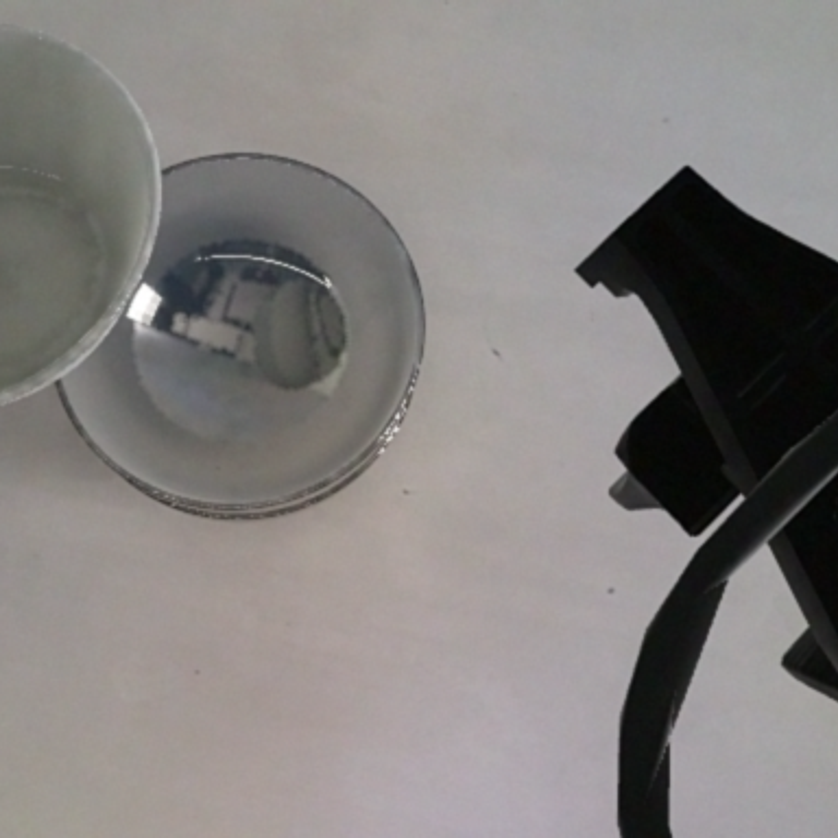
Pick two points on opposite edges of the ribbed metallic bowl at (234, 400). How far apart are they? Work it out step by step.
Physical size ≈ 14.0 cm
Opposite edges: (175, 503), (338, 178)
Size in the image = √((338 − 175)² + (503 − 178)²) = 364 px
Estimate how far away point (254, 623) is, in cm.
38.3
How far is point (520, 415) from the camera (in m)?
0.406
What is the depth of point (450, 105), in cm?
45.0
